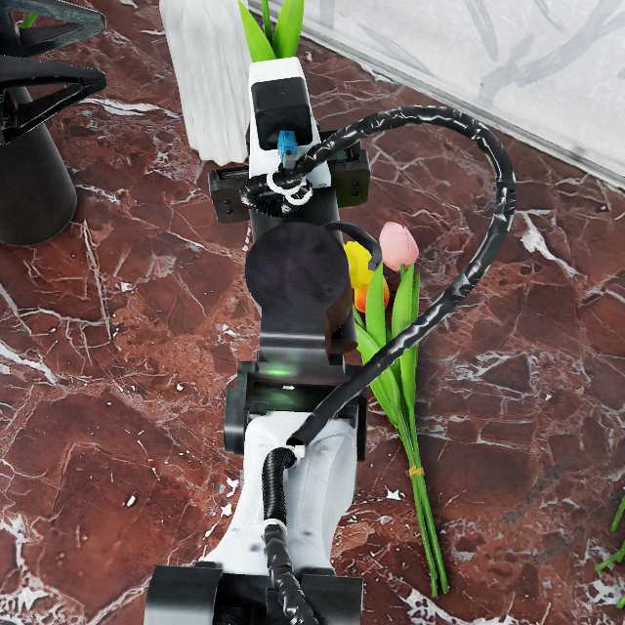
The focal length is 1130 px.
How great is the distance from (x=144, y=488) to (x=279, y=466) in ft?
1.431

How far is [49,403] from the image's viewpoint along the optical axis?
1.016 metres

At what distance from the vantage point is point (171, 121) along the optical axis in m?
1.181

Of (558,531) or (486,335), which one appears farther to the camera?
(486,335)

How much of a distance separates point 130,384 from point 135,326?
0.199 ft

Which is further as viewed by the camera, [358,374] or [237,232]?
[237,232]

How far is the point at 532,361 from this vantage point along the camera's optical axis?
101.5cm

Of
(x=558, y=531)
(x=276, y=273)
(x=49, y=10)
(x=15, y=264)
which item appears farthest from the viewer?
(x=15, y=264)

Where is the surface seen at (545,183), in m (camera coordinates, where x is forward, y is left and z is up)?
(1.115, -0.230, 0.128)

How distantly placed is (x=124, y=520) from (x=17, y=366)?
18.9 centimetres

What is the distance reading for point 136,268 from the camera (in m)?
1.088

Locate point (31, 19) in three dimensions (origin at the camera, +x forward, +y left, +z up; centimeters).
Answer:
(91.8, 22.9, 23.9)

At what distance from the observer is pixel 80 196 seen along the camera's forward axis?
3.727 ft

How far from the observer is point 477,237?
1086 millimetres

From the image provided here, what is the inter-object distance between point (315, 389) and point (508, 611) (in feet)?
1.073

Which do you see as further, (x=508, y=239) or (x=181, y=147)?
(x=181, y=147)

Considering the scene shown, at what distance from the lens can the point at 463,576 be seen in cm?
91.7

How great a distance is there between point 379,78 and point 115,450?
48.8 cm

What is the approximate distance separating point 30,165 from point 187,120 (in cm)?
17.3

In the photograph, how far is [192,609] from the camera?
0.467 metres

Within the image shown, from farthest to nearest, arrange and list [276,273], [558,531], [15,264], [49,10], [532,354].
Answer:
[15,264]
[532,354]
[558,531]
[49,10]
[276,273]

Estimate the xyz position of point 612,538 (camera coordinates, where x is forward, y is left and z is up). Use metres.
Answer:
(0.928, -0.247, -0.186)

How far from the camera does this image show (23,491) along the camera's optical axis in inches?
38.33
